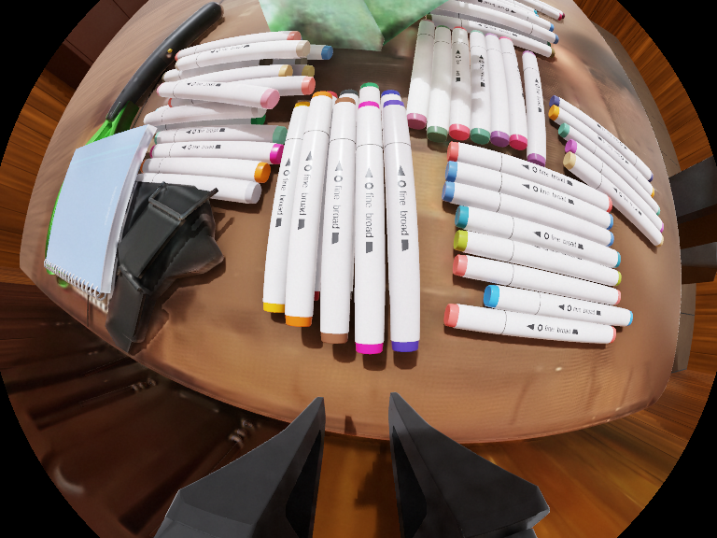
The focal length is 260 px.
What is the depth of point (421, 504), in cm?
6.1
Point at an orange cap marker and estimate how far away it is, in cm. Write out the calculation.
Location: (305, 226)
Edge pixels: (291, 226), (319, 229)
Apparent size = sqrt((319 - 291)**2 + (229 - 226)**2) = 28 px
Real size ~ 1.5 cm
Distance = focal length * real size / apparent size = 260 * 1.5 / 28 = 13.9 cm
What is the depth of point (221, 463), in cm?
24.2
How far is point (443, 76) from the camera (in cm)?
15.1
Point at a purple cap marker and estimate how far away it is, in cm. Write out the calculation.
Location: (409, 340)
Edge pixels: (388, 247), (418, 246)
Apparent size = sqrt((418 - 388)**2 + (247 - 246)**2) = 30 px
Real size ~ 1.5 cm
Distance = focal length * real size / apparent size = 260 * 1.5 / 30 = 13.0 cm
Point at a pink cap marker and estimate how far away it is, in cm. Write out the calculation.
Location: (368, 241)
Edge pixels: (354, 248), (384, 248)
Apparent size = 384 - 354 = 30 px
Real size ~ 1.5 cm
Distance = focal length * real size / apparent size = 260 * 1.5 / 30 = 13.0 cm
